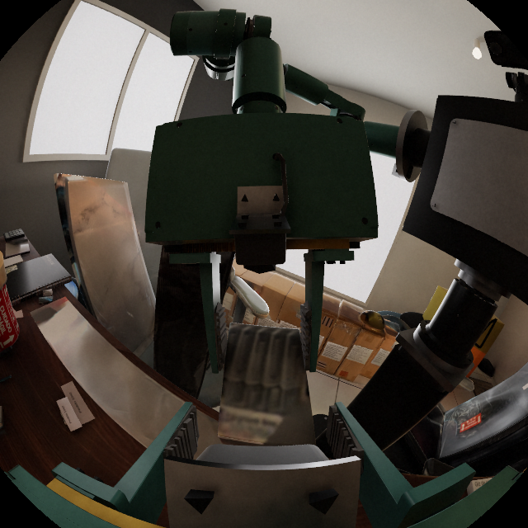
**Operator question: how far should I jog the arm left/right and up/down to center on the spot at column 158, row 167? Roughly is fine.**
Needs 7 cm left and 15 cm up to point at the spot at column 158, row 167.

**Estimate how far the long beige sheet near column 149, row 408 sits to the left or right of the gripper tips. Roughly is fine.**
About 17 cm left, I think.

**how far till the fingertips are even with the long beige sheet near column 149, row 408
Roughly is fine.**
16 cm forward.

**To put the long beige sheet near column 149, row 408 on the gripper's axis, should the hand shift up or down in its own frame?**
For pointing at the long beige sheet near column 149, row 408, the required vertical shift in the gripper's own frame is down.

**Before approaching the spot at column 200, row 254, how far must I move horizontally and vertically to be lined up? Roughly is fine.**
About 4 cm left and 10 cm up.

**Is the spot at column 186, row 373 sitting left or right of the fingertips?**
Confirmed: left.

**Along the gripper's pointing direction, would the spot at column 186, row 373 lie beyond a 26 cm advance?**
yes

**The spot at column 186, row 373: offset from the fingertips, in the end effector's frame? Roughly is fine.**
Measured from the fingertips in the gripper's frame, the spot at column 186, row 373 lies 18 cm left, 13 cm down and 37 cm forward.

